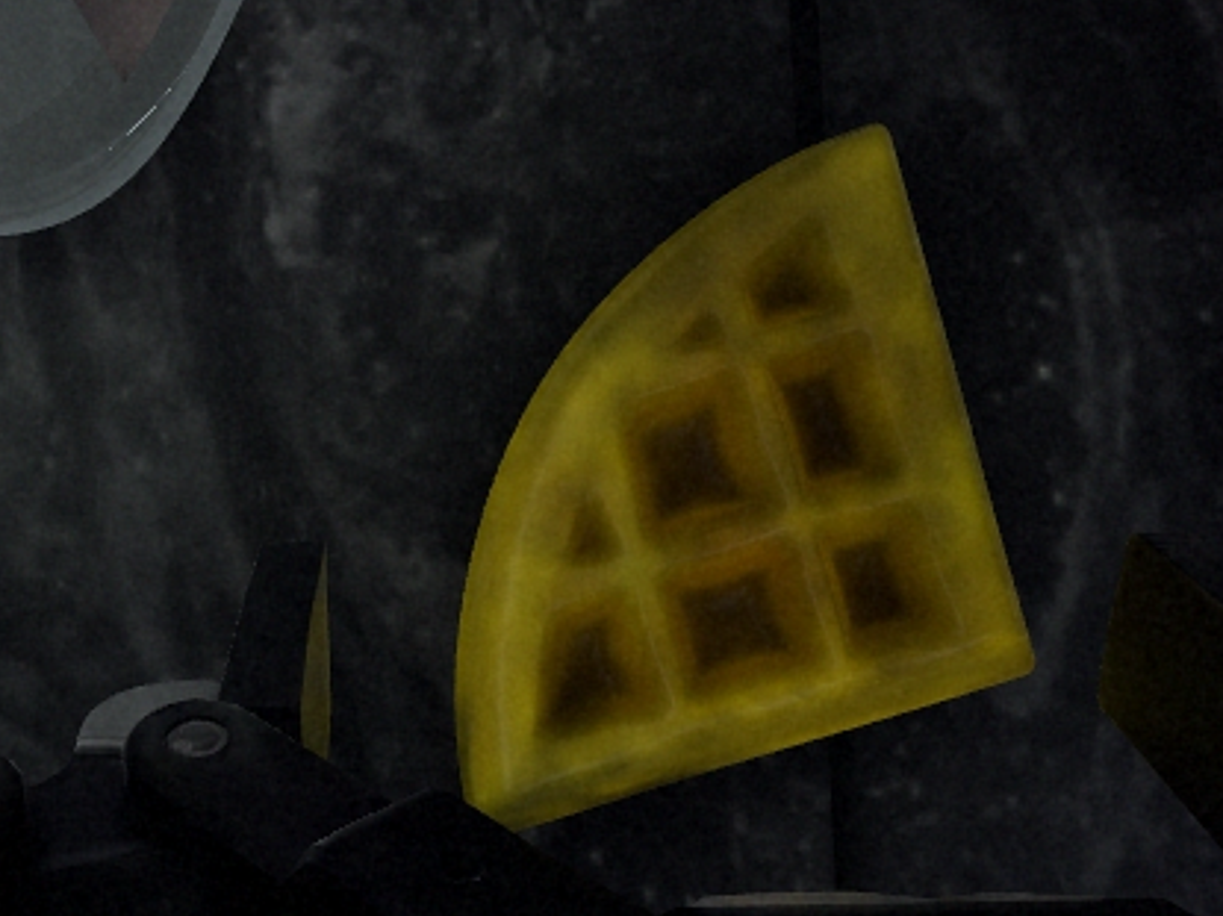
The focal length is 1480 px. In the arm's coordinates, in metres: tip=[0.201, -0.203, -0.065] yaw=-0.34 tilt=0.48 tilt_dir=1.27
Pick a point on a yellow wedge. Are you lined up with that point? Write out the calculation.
Yellow wedge: pixel (711, 590)
Where the gripper would land: (671, 568)
Offset right in the image ≈ 0.007 m
Offset up in the image ≈ -0.003 m
Image right, in the arm's axes = (cos(yaw), sin(yaw)) = (cos(-0.34), sin(-0.34)) = (0.943, -0.333)
Image up, in the arm's axes = (-sin(yaw), cos(yaw)) = (0.333, 0.943)
Move = offset right × image right + offset up × image up = 0.007 × (0.943, -0.333) + (-0.003) × (0.333, 0.943) = (0.006, -0.005) m
Target = tip + move = (0.201, -0.203) + (0.006, -0.005) = (0.207, -0.208) m
Distance to move = √(0.006² + (-0.005)²) = 0.008 m
Lined up (within 0.02 m)? 0.008 < 0.02, so yes
